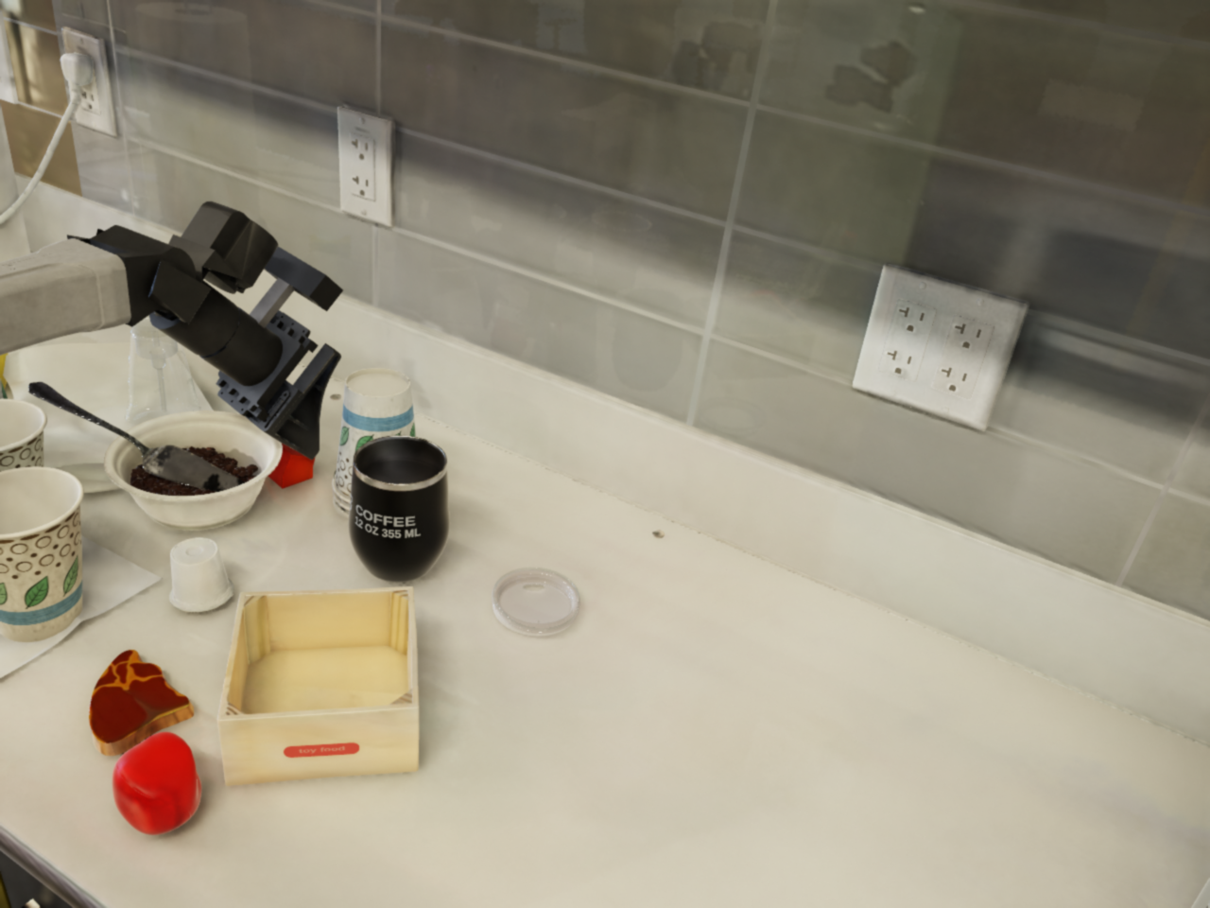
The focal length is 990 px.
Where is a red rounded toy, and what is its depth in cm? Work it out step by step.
Pixel: (143, 794)
Edge pixels: (134, 747), (183, 824)
Apparent span = √((183 - 134)² + (824 - 747)²) = 91 px
Real span ≈ 6.0 cm
Depth = focal length × real span / apparent span = 990 × 6.0 / 91 = 65.3 cm
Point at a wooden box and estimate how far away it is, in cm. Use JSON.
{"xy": [331, 685], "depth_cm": 77.6}
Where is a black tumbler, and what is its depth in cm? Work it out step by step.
Pixel: (400, 503)
Edge pixels: (398, 435), (398, 582)
Apparent span = 582 - 435 = 147 px
Real span ≈ 13.2 cm
Depth = focal length × real span / apparent span = 990 × 13.2 / 147 = 88.9 cm
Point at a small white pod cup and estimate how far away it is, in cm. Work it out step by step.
Pixel: (205, 588)
Edge pixels: (201, 537), (201, 611)
Apparent span = 611 - 537 = 74 px
Real span ≈ 6.2 cm
Depth = focal length × real span / apparent span = 990 × 6.2 / 74 = 82.9 cm
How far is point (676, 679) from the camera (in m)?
0.834
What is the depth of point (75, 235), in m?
1.355
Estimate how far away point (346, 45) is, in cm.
101.1
